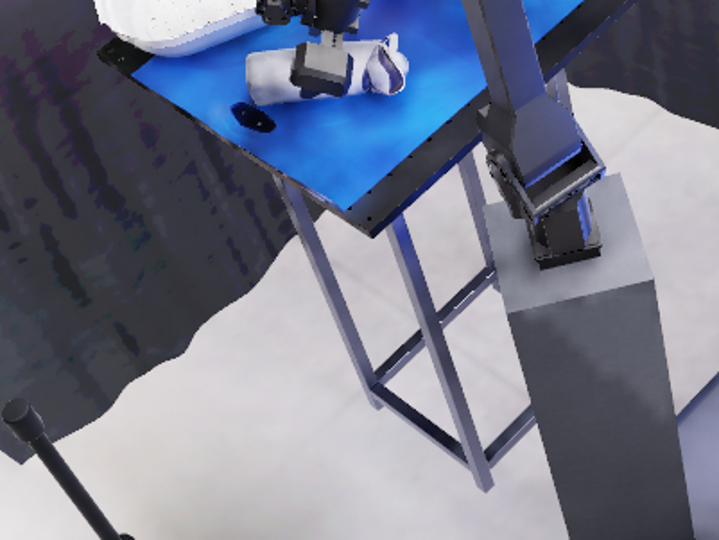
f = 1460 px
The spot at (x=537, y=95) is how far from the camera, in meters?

roughly 1.28 m

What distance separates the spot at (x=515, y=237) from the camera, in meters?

roughly 1.43 m

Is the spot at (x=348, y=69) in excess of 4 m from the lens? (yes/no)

no

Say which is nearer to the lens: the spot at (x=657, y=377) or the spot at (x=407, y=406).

the spot at (x=657, y=377)

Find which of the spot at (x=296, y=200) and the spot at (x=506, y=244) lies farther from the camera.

the spot at (x=296, y=200)

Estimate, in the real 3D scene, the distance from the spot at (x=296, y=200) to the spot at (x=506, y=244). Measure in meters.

roughly 0.53 m

